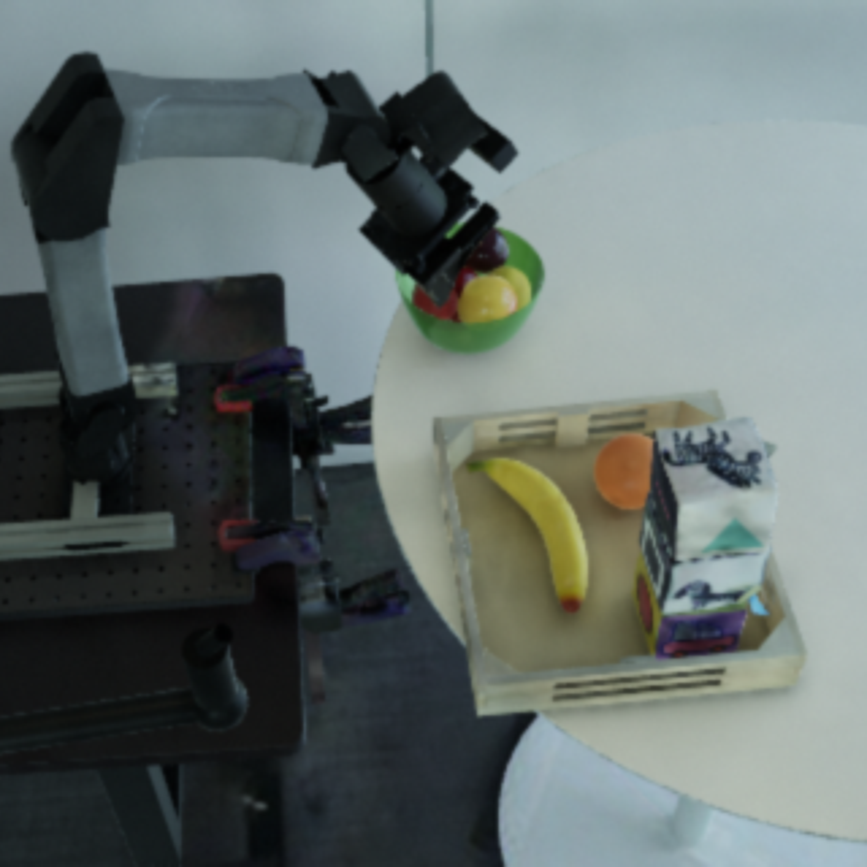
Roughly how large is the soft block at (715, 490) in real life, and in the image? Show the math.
True size ≈ 10.7 cm
Edge pixels: (709, 422), (722, 554)
Size in the image = √((722 − 709)² + (554 − 422)²) = 133 px
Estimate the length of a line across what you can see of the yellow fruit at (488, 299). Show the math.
True size ≈ 6.0 cm
Edge pixels: (457, 299), (516, 299)
Size in the image = 516 − 457 = 59 px
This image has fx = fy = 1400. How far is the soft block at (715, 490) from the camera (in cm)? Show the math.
Depth = focal length × true size / size in the image = 1400 × 10.7 / 133 = 112.6 cm
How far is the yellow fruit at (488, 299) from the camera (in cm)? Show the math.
Depth = focal length × true size / size in the image = 1400 × 6.0 / 59 = 142.4 cm
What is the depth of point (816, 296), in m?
1.512
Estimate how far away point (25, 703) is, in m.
1.302
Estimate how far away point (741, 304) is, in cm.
151.5
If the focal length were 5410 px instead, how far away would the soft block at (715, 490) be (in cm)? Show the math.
Depth = focal length × true size / size in the image = 5410 × 10.7 / 133 = 435.2 cm
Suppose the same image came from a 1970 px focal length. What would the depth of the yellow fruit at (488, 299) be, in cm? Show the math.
Depth = focal length × true size / size in the image = 1970 × 6.0 / 59 = 200.3 cm
